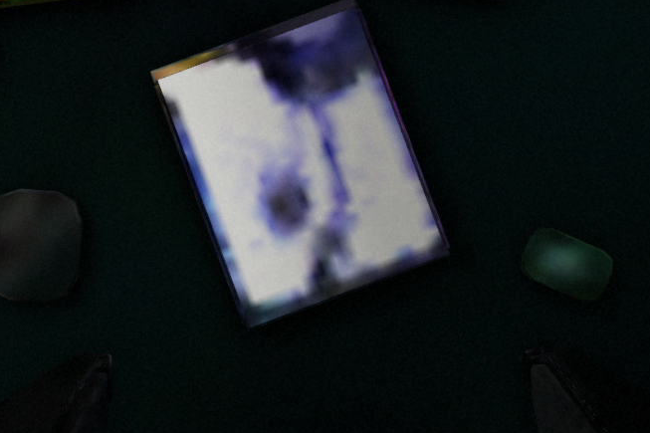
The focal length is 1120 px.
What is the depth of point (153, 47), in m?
0.14
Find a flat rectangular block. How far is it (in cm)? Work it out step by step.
Position in the image: (292, 100)
Edges: (252, 34), (349, 293)
Apparent size = √((349 - 252)² + (293 - 34)²) = 277 px
True size ≈ 3.4 cm
Depth = focal length · true size / apparent size = 1120 · 3.4 / 277 = 13.7 cm
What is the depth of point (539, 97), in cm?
14.1
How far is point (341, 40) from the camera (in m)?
0.14
